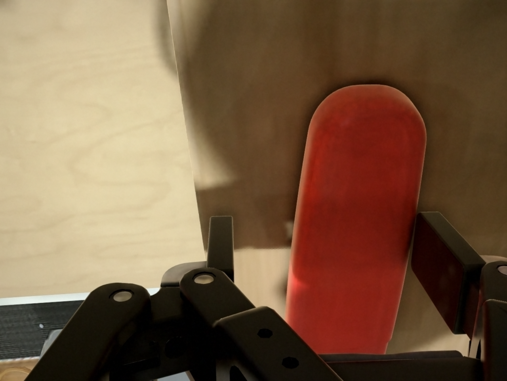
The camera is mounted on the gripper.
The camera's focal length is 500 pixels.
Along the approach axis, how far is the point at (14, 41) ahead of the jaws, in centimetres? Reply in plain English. Measured along the approach axis, the fingertips are short of the point at (14, 41) by 7 cm.
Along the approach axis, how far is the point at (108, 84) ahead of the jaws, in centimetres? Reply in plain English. Measured along the approach axis, the fingertips are short of the point at (108, 84) by 7 cm.
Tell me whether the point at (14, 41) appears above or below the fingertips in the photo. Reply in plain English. The point at (14, 41) appears above the fingertips in the photo.
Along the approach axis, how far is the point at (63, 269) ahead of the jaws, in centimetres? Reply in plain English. Measured along the approach axis, the fingertips are short of the point at (63, 269) by 10 cm.
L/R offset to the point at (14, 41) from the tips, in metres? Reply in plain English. The lateral shift required before the jaws line up with the point at (14, 41) is 0.12 m left.
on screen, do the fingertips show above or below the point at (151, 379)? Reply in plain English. The fingertips appear above the point at (151, 379) in the frame.
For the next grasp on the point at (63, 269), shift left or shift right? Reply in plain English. Relative to the end effector, the point at (63, 269) falls on the left.
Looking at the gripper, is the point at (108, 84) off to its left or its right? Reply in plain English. Aligning the TCP with the point at (108, 84) requires a shift to the left.
